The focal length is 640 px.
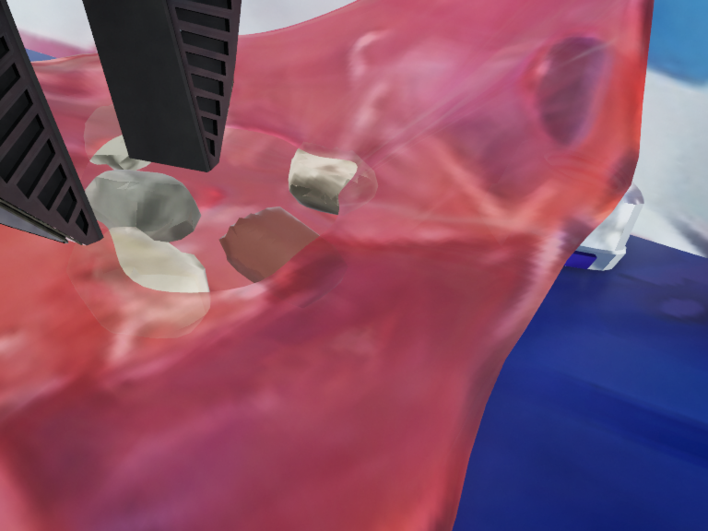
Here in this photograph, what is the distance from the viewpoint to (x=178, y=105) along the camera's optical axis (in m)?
0.144

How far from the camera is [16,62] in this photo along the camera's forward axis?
0.350 ft

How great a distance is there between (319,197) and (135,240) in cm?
7.5

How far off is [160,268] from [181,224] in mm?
42

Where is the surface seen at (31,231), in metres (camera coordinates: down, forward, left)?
(-0.007, 0.128, 0.065)

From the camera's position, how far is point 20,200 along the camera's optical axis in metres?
0.112

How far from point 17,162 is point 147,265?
0.149 ft

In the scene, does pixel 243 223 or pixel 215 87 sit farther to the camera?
pixel 243 223

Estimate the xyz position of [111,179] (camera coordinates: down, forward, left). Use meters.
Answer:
(-0.025, 0.186, 0.071)

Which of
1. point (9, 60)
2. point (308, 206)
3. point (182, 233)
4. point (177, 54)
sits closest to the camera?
point (9, 60)

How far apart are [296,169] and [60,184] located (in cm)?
10.9

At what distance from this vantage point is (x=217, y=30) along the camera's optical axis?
0.144 m

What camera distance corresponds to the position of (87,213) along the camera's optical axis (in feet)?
0.407

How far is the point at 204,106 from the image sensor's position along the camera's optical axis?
14.7 cm

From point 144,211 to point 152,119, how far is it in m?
0.040

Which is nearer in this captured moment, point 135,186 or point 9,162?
point 9,162

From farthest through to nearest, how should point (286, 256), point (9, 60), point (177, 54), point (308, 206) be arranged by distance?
point (308, 206) > point (286, 256) > point (177, 54) > point (9, 60)

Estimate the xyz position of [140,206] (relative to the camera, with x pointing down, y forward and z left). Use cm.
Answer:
(-1.7, 18.3, 6.1)

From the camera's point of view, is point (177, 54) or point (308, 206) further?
point (308, 206)

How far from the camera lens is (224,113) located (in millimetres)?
151

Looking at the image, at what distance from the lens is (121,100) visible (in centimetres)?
15.3

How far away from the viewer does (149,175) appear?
7.60 inches

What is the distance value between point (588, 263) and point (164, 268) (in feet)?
0.485
